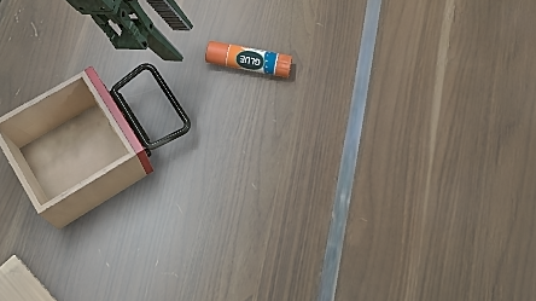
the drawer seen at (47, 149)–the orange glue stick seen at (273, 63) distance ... 0.28 m
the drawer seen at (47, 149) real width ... 0.19 m
